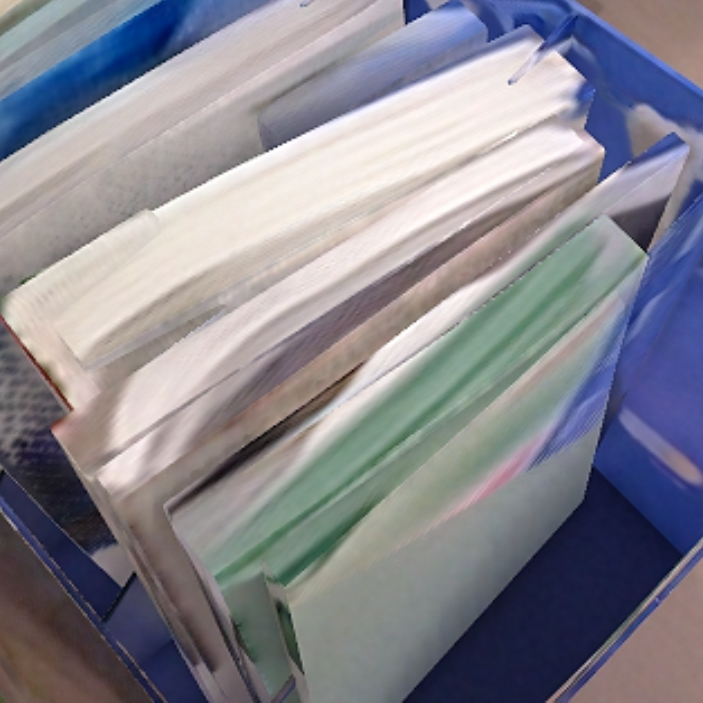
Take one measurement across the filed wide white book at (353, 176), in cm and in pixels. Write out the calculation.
Physical size ≈ 19.6 cm
Edges: (55, 331), (569, 65)
Size in pixels = √((569 - 55)² + (331 - 65)²) = 579 px
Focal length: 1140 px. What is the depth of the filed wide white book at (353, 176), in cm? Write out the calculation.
Distance from the camera = focal length × physical size / size in pixels = 1140 × 19.6 / 579 = 38.6 cm
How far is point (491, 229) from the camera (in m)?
0.38
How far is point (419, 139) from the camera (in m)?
0.39
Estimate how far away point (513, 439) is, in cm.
40.5
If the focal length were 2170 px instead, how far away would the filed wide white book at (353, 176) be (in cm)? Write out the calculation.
Distance from the camera = focal length × physical size / size in pixels = 2170 × 19.6 / 579 = 73.5 cm
